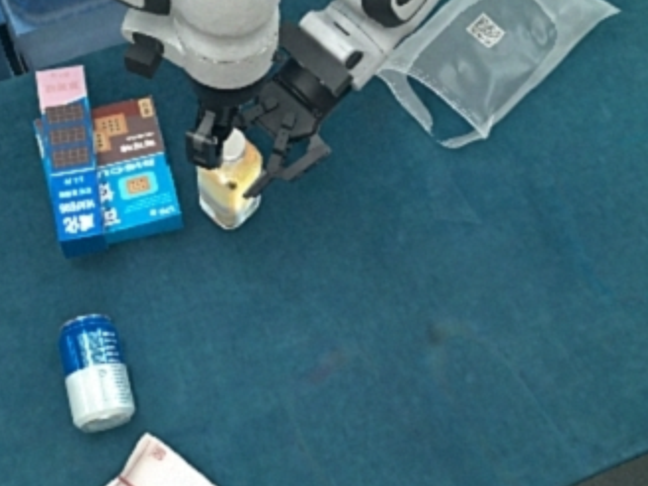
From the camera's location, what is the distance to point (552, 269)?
4.382 ft

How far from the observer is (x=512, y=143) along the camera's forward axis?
4.563ft

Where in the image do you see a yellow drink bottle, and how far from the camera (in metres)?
[226, 192], 1.211 metres

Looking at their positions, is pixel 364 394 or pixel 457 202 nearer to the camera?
pixel 364 394

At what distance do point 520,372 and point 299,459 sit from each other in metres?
0.269

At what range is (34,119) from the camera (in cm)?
136.0

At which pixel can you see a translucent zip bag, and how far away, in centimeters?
[498, 34], 136.0 centimeters

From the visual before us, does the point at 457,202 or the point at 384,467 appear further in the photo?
the point at 457,202

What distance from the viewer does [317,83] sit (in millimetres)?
1213

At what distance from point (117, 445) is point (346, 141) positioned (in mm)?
448

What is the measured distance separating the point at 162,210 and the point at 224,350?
0.172 m

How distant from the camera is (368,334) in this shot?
1.293 meters

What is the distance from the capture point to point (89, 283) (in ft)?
4.241

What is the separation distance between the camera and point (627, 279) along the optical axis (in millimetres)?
1337

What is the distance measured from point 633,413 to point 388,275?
0.316 metres

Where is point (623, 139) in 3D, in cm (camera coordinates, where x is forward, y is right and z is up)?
(140.3, 37.0, 12.8)

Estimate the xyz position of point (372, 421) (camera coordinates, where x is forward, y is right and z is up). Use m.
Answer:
(1.258, 0.053, -0.197)

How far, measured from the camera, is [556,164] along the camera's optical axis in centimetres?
138.4
